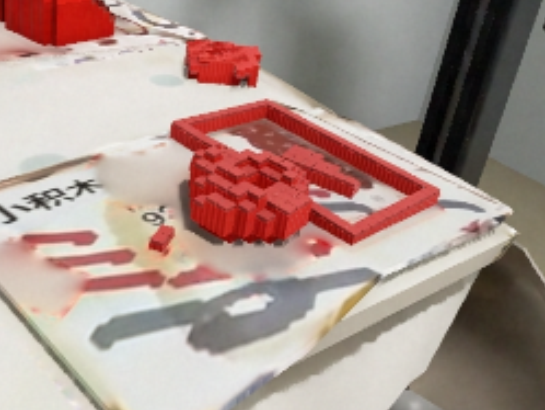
So how far away from us is the small red block toy at (316, 172) in this picture, in millimetres? around 379 millimetres
Length of the straight line joining the white printed sheet at (84, 220) and the small red block toy at (316, 172), in millimetres? around 136 millimetres
Depth check: which is nearer the camera, the white printed sheet at (84, 220) or point (114, 345)? point (114, 345)
Can you tell how far point (7, 71) is from the camera, in millimetres? around 466 millimetres
what depth is point (309, 386) at
Measure in millimetres. around 376 millimetres
Of point (322, 279) and point (430, 305), which one is farther from the camera? point (430, 305)
What is the distance between point (114, 345) and point (95, 279), measured point to point, in millimetres? around 40 millimetres
Does point (189, 20) fall at a range of less than 1000 millimetres from the camera? Answer yes or no. no
